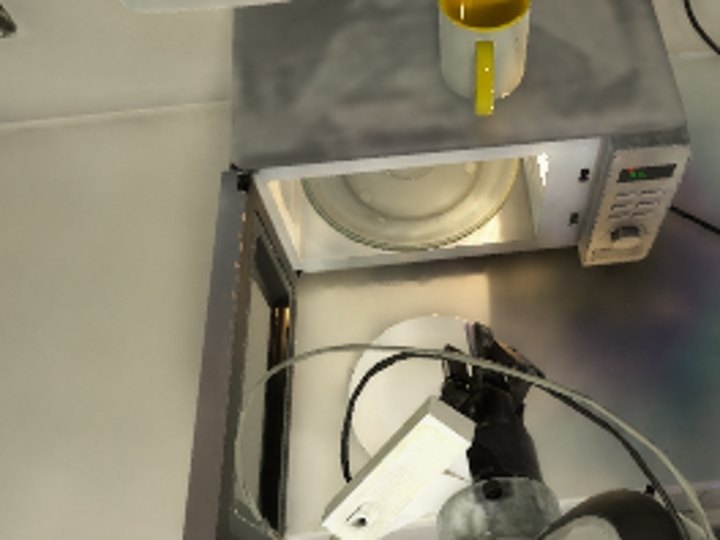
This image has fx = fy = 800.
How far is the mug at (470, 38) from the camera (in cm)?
70.8
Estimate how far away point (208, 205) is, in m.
1.005
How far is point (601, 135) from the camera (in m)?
0.742
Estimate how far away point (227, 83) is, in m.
1.044
